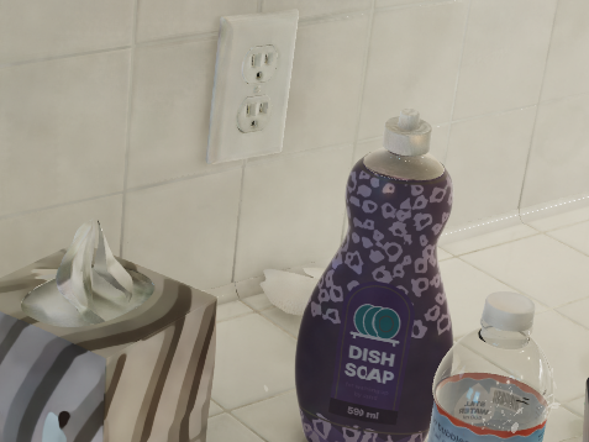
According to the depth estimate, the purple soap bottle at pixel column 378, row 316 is 97.3 centimeters from the camera.
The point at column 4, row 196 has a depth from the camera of 104.2 centimeters.
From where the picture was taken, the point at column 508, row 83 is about 134.3 centimeters away.
